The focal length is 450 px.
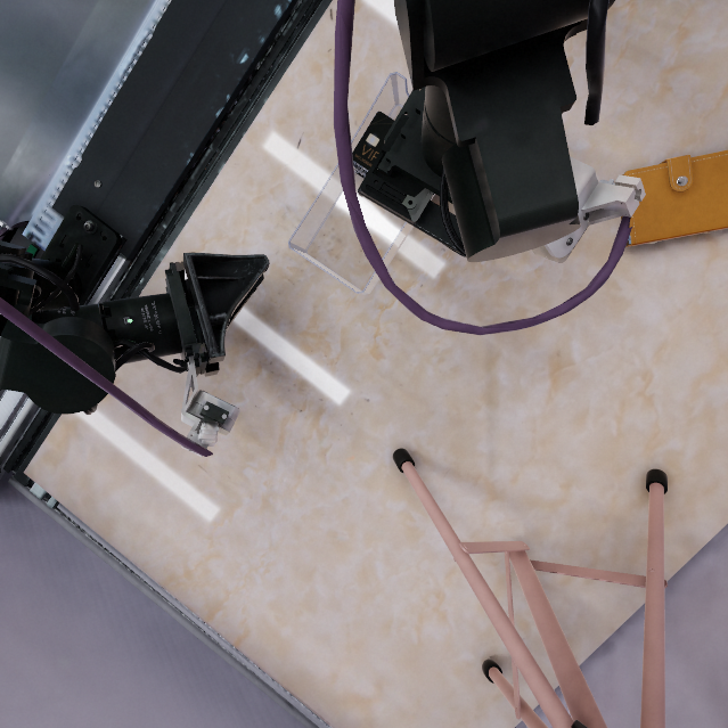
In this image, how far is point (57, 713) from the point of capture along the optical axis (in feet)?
1.595

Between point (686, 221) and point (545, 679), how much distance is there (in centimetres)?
43.8

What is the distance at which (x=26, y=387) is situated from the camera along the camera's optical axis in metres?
0.302

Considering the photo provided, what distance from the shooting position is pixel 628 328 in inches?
19.42

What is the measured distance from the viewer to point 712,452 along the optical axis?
1.630 ft

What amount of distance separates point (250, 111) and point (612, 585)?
0.703 metres

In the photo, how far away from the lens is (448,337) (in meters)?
0.519

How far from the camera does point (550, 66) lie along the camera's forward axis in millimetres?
193

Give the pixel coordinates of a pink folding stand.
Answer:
(653, 677)

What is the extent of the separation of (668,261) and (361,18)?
422mm

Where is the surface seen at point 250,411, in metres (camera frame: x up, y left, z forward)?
(-0.059, 0.141, 0.560)

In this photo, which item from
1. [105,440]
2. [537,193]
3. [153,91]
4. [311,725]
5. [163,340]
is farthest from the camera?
[311,725]

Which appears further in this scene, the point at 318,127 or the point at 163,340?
the point at 318,127

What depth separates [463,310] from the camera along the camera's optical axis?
0.514 meters

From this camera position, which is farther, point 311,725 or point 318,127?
point 311,725

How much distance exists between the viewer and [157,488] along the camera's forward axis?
1.929 ft

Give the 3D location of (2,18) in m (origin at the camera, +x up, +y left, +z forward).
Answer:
(0.411, 0.430, 0.538)

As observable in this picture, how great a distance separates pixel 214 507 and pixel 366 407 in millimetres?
238
